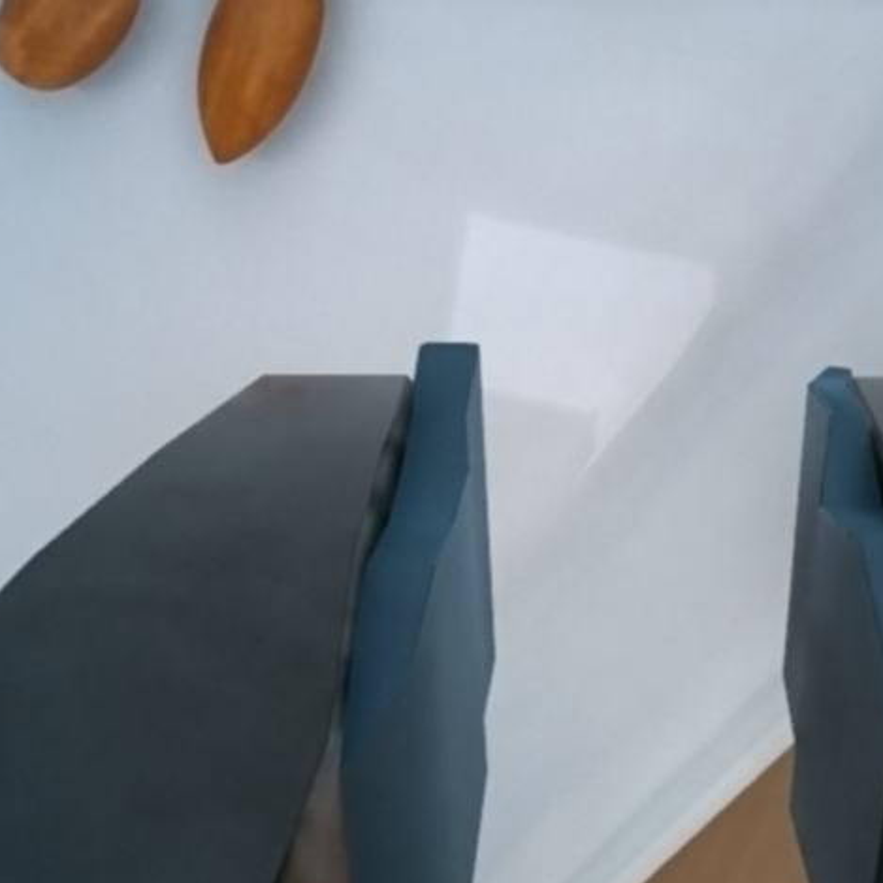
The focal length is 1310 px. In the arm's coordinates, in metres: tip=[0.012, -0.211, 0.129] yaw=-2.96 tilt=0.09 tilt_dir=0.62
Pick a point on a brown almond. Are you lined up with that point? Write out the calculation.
Brown almond: pixel (247, 61)
Going straight down, the gripper lands at: (674, 163)
Gap right in the image ≈ -0.042 m
Gap up in the image ≈ 0.013 m
Image right, in the arm's axes = (cos(yaw), sin(yaw)) = (cos(-2.96), sin(-2.96)) = (-0.984, -0.181)
Image up, in the arm's axes = (-sin(yaw), cos(yaw)) = (0.181, -0.984)
Move = gap right · image right + gap up · image up = -0.042 · (-0.984, -0.181) + 0.013 · (0.181, -0.984) = (0.044, -0.005) m
Goal = tip + move = (0.012, -0.211) + (0.044, -0.005) = (0.056, -0.216) m
Length of the move = √(0.044² + (-0.005)²) = 0.044 m
Lined up (within 0.02 m)? 0.044 ≥ 0.02, so no
